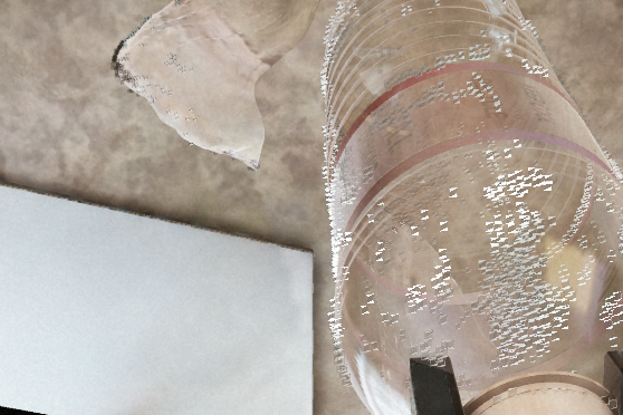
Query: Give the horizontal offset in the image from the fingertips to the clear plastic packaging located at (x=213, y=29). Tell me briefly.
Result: 85 mm to the left.
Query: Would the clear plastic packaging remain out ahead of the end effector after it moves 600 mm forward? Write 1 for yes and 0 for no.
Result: 0
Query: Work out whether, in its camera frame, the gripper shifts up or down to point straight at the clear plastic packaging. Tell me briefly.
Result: Up, in the camera frame.
